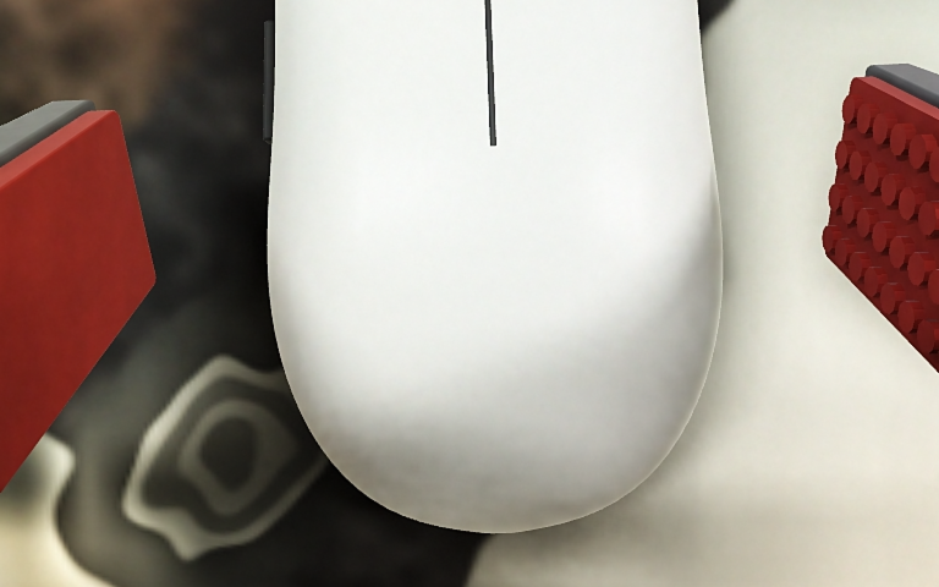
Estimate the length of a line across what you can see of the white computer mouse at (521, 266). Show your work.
True size ≈ 5.2 cm
Endpoints: (268, 266), (722, 266)
Size in the image = 722 − 268 = 454 px
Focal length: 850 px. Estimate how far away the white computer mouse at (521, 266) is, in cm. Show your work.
Distance = focal length × true size ÷ size in the image = 850 × 5.2 ÷ 454 = 9.7 cm
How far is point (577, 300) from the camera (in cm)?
9.0
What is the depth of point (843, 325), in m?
0.123
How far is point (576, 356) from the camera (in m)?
0.091
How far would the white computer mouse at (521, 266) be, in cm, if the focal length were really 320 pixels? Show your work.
Distance = focal length × true size ÷ size in the image = 320 × 5.2 ÷ 454 = 3.7 cm
